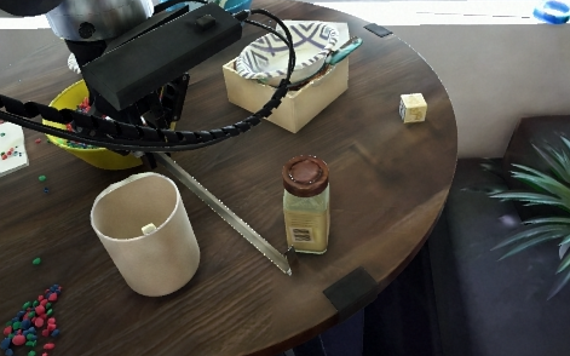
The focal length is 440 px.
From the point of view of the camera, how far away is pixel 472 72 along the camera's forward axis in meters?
1.28

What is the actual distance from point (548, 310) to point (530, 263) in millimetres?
135

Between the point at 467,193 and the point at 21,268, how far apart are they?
1.24m

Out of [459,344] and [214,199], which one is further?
[459,344]

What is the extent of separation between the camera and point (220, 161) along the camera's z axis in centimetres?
58.4

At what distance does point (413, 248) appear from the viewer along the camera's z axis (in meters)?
0.47

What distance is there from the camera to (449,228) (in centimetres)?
130.9

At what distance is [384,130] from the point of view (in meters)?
0.60

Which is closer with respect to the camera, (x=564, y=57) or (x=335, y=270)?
(x=335, y=270)

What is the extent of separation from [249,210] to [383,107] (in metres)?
0.26

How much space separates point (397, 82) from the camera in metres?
0.68

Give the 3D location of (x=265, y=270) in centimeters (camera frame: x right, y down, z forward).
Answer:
(-2.0, 9.7, 46.7)

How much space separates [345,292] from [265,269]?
0.284ft

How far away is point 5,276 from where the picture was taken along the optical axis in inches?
19.17

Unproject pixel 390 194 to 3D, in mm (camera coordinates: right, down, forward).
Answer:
(127, 19, 525)

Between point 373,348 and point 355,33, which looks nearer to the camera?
point 355,33

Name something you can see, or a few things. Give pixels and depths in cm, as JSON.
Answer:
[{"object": "blue tape roll", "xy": [539, 10], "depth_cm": 113.5}, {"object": "off-white pitcher", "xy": [117, 220], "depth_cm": 44.7}, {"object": "spice jar", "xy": [305, 223], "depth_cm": 43.7}, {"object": "silver ladle", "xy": [247, 233], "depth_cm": 47.7}]

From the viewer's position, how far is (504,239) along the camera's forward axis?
1063 millimetres
